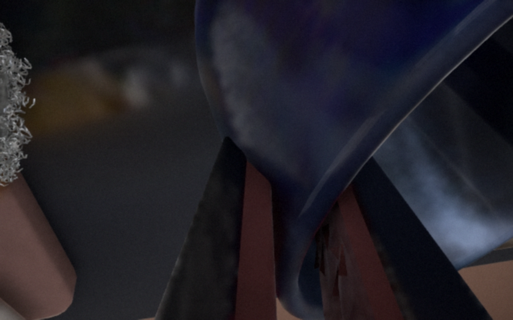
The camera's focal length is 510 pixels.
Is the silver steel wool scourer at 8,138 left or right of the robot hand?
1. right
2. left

2

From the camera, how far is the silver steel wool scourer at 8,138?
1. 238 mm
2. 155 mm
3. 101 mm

2

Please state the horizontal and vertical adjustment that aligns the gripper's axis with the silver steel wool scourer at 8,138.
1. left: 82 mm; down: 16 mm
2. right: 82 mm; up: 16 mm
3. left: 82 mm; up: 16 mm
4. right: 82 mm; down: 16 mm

1

